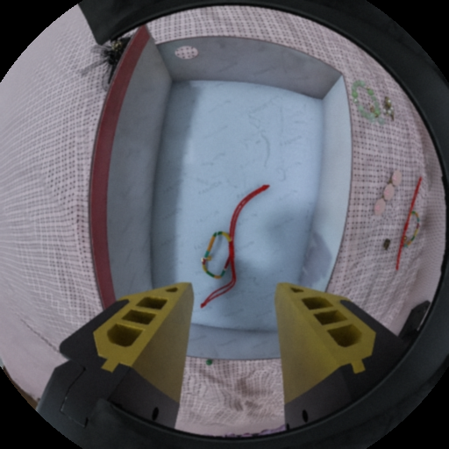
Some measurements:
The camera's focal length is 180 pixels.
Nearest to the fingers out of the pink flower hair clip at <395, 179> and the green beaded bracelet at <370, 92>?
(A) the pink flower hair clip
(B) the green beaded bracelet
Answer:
A
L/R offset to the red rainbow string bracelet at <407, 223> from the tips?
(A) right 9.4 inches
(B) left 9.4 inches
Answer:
A
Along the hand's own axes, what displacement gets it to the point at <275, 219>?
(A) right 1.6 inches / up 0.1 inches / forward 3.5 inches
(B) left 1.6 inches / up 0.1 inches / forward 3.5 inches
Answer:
A
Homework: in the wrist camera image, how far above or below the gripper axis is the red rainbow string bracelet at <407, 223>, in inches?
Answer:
Up 0.2 inches.
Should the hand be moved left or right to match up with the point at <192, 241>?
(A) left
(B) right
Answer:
A
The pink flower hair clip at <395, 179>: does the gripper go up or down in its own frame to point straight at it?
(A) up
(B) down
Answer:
A
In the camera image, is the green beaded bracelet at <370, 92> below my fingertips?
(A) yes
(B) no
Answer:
B
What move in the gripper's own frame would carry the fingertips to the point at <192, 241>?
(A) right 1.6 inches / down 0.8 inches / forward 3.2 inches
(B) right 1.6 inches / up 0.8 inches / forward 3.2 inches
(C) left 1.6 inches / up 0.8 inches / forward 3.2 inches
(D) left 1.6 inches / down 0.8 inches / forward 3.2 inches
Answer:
D
